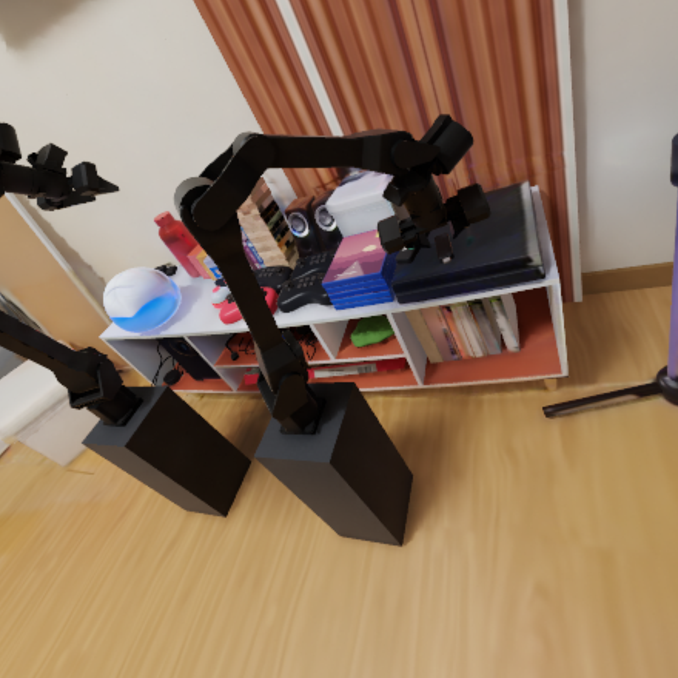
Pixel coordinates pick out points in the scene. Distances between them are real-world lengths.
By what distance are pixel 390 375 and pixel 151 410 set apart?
1.749 ft

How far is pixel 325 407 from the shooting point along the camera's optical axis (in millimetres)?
664

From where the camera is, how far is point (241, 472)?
3.571 ft

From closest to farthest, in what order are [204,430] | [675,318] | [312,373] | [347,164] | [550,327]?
[347,164]
[675,318]
[550,327]
[204,430]
[312,373]

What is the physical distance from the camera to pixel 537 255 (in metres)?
0.586

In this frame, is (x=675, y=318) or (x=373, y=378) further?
(x=373, y=378)

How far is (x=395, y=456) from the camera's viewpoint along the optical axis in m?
0.812

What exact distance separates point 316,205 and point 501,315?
50.2cm

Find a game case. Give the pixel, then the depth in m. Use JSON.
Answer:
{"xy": [367, 253], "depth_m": 0.783}

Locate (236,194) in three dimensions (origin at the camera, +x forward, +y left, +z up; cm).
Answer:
(40.6, 10.8, 15.6)

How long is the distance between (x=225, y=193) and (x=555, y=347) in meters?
0.721

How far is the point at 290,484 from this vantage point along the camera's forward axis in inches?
28.15

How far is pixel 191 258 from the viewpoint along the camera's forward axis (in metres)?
1.148

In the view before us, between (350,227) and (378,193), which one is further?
(350,227)

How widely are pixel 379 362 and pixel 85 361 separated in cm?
62.1

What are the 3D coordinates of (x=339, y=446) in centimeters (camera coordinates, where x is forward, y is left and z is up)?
(62.1, -0.5, -15.9)

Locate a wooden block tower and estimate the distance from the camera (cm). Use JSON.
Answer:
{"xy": [262, 234], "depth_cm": 96.6}

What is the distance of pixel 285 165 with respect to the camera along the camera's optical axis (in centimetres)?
43.3

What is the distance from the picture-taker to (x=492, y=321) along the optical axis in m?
0.821

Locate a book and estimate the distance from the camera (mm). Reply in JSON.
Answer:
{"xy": [429, 313], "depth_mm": 815}
